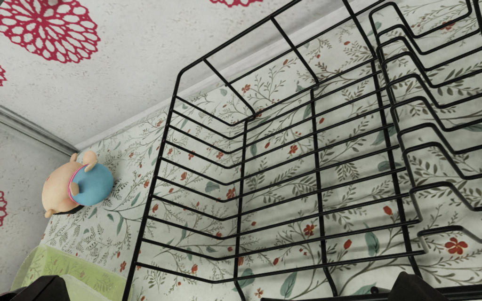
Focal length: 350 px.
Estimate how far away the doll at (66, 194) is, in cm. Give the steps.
Real size ≈ 15.5 cm
Edges: (45, 212), (102, 164)
Apparent size = √((102 − 45)² + (212 − 164)²) = 75 px
Depth = focal length × real size / apparent size = 350 × 15.5 / 75 = 72.3 cm
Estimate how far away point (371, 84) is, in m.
0.422
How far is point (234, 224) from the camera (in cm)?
45.7
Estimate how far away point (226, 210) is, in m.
0.479
